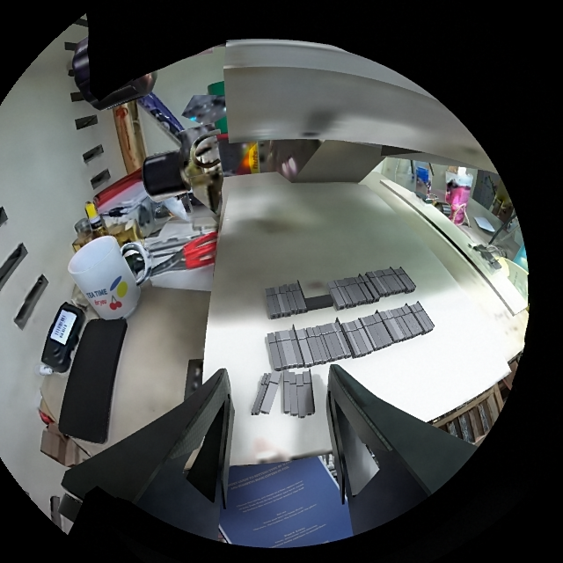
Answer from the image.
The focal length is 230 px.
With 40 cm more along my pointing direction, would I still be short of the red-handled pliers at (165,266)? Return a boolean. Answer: false
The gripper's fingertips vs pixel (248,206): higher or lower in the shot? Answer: lower
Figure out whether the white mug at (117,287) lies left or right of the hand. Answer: left
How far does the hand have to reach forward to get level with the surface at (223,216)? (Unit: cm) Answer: 18.8 cm
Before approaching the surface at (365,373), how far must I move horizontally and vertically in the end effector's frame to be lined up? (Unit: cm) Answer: right 4.9 cm, down 1.3 cm
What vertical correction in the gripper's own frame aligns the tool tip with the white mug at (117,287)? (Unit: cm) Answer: down 2.1 cm
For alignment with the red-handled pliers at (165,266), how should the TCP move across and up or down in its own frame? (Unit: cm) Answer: left 17.5 cm, down 2.6 cm
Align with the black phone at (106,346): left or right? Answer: left
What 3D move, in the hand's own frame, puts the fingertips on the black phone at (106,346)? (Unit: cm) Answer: left 21.8 cm, down 8.3 cm, forward 11.2 cm
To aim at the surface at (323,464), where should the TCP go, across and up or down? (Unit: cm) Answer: right 7.4 cm, down 31.0 cm
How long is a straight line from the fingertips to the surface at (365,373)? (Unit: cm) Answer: 5.2 cm
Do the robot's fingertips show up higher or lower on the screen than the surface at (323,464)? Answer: higher
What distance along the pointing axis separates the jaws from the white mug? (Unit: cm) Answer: 15.9 cm
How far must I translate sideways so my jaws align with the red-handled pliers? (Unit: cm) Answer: left 17.5 cm
